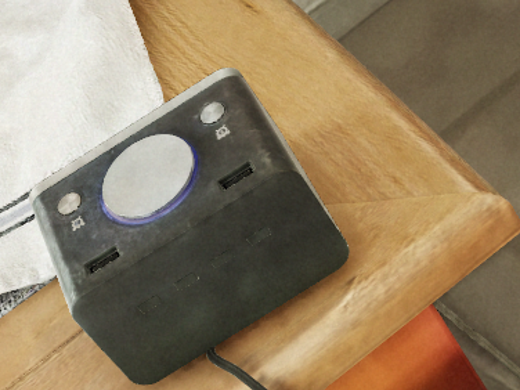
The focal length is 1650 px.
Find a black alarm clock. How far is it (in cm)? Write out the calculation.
Pixel: (168, 233)
Endpoints: (66, 301), (296, 157)
Size in the image = sqrt((296 - 66)**2 + (301 - 157)**2) = 271 px
True size ~ 9.9 cm
Distance from the camera = focal length * true size / size in the image = 1650 * 9.9 / 271 = 60.3 cm
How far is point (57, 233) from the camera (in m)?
0.626
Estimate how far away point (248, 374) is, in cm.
63.1
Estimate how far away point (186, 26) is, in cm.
78.0
